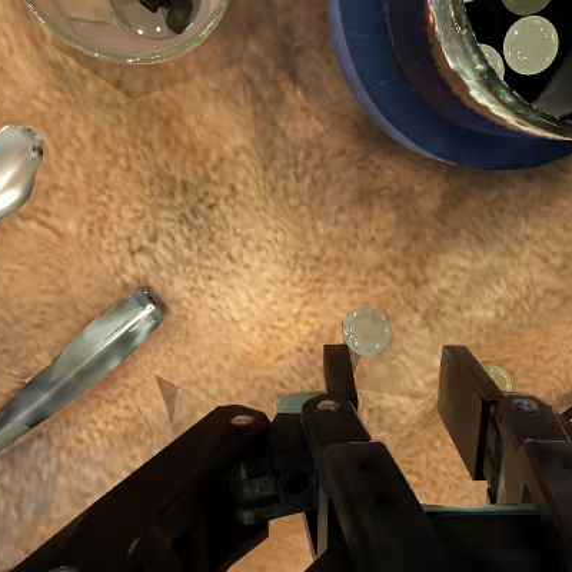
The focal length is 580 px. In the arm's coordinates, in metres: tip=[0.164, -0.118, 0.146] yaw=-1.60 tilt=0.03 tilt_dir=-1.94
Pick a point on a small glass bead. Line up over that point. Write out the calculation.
Small glass bead: pixel (363, 336)
Going straight down, the gripper lands at: (366, 323)
Offset right in the picture ≈ -0.001 m
Offset up in the picture ≈ -0.005 m
Picture right, in the arm's axes = (cos(yaw), sin(yaw)) = (cos(-1.60), sin(-1.60)) = (-0.029, -1.000)
Picture up, in the arm's axes = (-sin(yaw), cos(yaw)) = (1.000, -0.029)
Move = offset right × picture right + offset up × picture up = -0.001 × (-0.029, -1.000) + (-0.005) × (1.000, -0.029) = (-0.005, 0.001) m
Target = tip + move = (0.164, -0.118) + (-0.005, 0.001) = (0.159, -0.117) m
Distance to move = √((-0.005)² + 0.001²) = 0.005 m
Already lined up (within 0.02 m)? 0.005 < 0.02, so yes
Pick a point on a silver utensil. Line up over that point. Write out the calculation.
Silver utensil: pixel (63, 378)
Going straight down, the gripper lands at: (366, 323)
Offset right in the picture ≈ -0.113 m
Offset up in the picture ≈ -0.023 m
Picture right, in the arm's axes = (cos(yaw), sin(yaw)) = (cos(-1.60), sin(-1.60)) = (-0.029, -1.000)
Picture up, in the arm's axes = (-sin(yaw), cos(yaw)) = (1.000, -0.029)
Move = offset right × picture right + offset up × picture up = -0.113 × (-0.029, -1.000) + (-0.023) × (1.000, -0.029) = (-0.020, 0.114) m
Target = tip + move = (0.164, -0.118) + (-0.020, 0.114) = (0.144, -0.004) m
Distance to move = √((-0.020)² + 0.114²) = 0.116 m
Already lined up (within 0.02 m)? 0.116 ≥ 0.02, so no
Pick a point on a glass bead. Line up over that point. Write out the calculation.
Glass bead: pixel (522, 45)
Going straight down, the gripper lands at: (366, 323)
Offset right in the picture ≈ 0.044 m
Offset up in the picture ≈ 0.097 m
Picture right, in the arm's axes = (cos(yaw), sin(yaw)) = (cos(-1.60), sin(-1.60)) = (-0.029, -1.000)
Picture up, in the arm's axes = (-sin(yaw), cos(yaw)) = (1.000, -0.029)
Move = offset right × picture right + offset up × picture up = 0.044 × (-0.029, -1.000) + 0.097 × (1.000, -0.029) = (0.096, -0.047) m
Target = tip + move = (0.164, -0.118) + (0.096, -0.047) = (0.260, -0.165) m
Distance to move = √(0.096² + (-0.047)²) = 0.107 m
Already lined up (within 0.02 m)? 0.107 ≥ 0.02, so no
